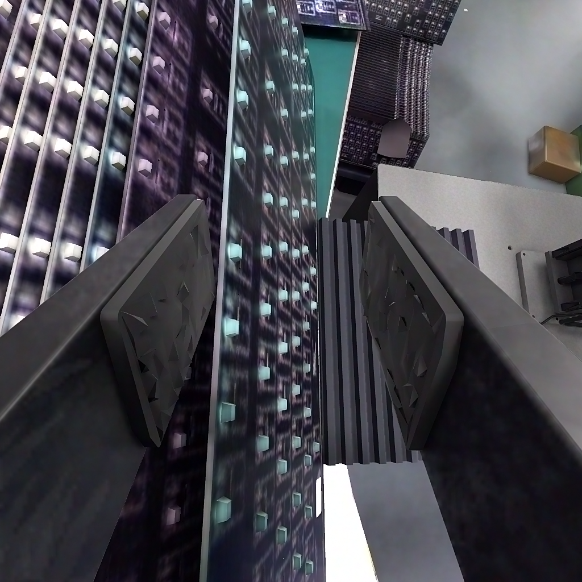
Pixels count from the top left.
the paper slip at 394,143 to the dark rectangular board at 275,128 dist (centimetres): 89.7
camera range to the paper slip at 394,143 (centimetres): 92.1
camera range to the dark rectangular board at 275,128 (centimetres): 13.6
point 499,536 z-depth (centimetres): 3.1
